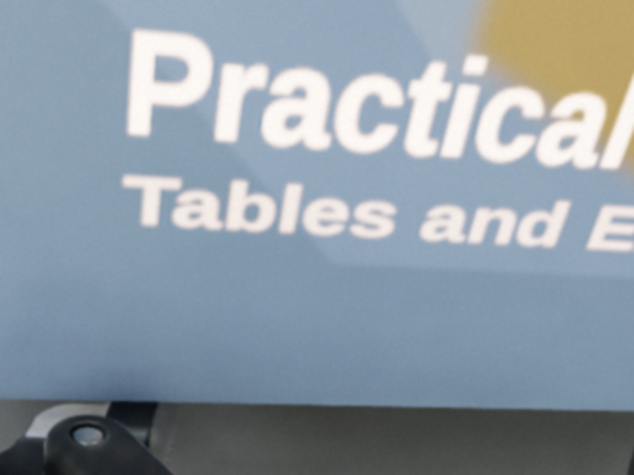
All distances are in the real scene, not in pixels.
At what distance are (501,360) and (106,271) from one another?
0.204 feet

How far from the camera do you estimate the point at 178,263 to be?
0.365 ft

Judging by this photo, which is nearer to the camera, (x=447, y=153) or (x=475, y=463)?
(x=447, y=153)

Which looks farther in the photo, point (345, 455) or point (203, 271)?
point (345, 455)

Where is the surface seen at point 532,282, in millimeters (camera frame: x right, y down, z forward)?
(31, 7, 124)

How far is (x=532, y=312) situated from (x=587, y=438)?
96mm

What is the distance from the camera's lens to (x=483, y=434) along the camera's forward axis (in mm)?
202

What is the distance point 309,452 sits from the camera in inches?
7.63

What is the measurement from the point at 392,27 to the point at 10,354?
0.067 metres

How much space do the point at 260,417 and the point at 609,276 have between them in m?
0.088

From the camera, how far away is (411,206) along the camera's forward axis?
0.114m

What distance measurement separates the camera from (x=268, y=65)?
0.100 metres

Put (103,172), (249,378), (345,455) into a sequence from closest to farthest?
(103,172), (249,378), (345,455)

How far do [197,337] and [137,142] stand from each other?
0.031m

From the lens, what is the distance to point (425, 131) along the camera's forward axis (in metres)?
0.109

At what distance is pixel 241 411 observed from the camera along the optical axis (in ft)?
0.602

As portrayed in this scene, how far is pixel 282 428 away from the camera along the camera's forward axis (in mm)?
188

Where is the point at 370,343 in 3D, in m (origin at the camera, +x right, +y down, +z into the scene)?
(0.008, 0.016, 0.124)

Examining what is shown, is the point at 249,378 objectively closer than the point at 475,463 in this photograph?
Yes

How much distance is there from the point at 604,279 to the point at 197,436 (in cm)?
9.8

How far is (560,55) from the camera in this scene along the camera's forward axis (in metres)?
0.107

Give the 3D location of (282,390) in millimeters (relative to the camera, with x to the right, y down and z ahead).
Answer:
(-5, 23, 126)

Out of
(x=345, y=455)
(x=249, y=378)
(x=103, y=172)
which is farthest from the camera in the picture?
(x=345, y=455)
